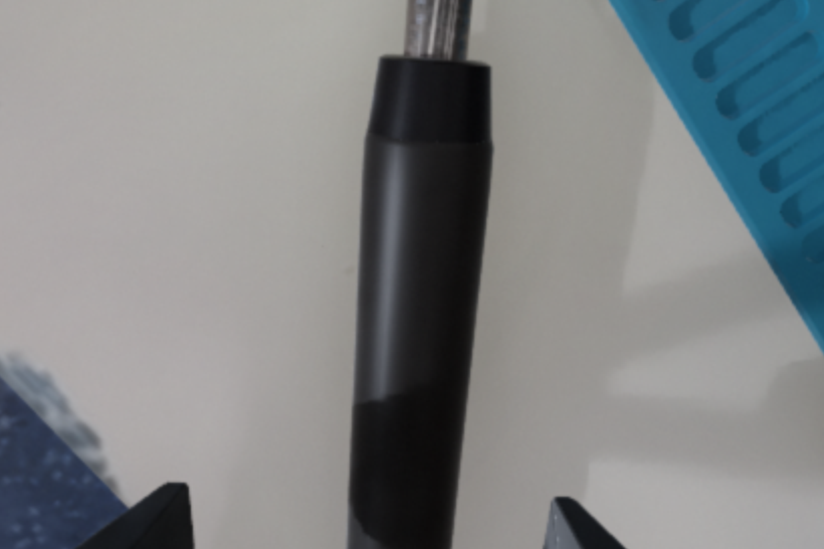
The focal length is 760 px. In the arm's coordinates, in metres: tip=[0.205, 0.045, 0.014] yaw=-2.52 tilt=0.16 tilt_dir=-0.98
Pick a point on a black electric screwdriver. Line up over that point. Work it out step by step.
Black electric screwdriver: at (429, 290)
Going straight down, the gripper lands at: (372, 499)
Error right in the image ~ 0.007 m
Error up in the image ~ 0.033 m
Image right, in the arm's axes = (cos(yaw), sin(yaw)) = (cos(-2.52), sin(-2.52)) = (-0.813, -0.582)
Image up, in the arm's axes = (-sin(yaw), cos(yaw)) = (0.582, -0.813)
Move = error right * image right + error up * image up = 0.007 * (-0.813, -0.582) + 0.033 * (0.582, -0.813) = (0.014, -0.031) m
Target = tip + move = (0.205, 0.045) + (0.014, -0.031) = (0.219, 0.014) m
Distance to move = sqrt(0.014**2 + (-0.031)**2) = 0.034 m
Already lined up (within 0.02 m)? 0.034 >= 0.02, so no
